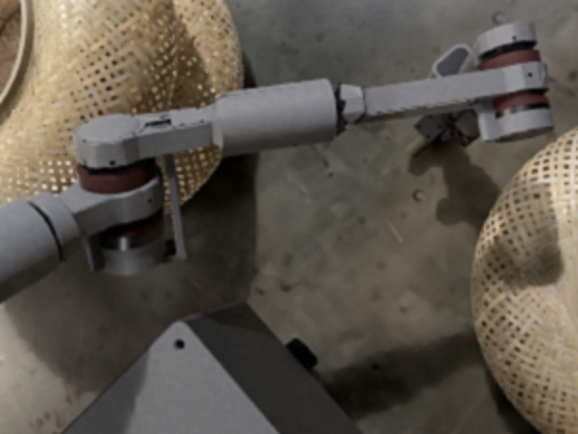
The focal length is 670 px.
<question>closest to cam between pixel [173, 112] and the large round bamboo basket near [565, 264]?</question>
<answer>Pixel [173, 112] is the nearer one.</answer>
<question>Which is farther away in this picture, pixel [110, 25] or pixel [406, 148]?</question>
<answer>Pixel [406, 148] is farther.</answer>
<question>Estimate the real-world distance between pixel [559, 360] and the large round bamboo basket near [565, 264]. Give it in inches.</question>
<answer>I get 4.0 in.</answer>
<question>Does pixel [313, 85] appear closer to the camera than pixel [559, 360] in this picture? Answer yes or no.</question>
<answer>yes</answer>
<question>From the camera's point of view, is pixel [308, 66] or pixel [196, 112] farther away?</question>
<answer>It's pixel [308, 66].</answer>
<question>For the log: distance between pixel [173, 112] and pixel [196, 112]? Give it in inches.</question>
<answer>roughly 0.8 in</answer>
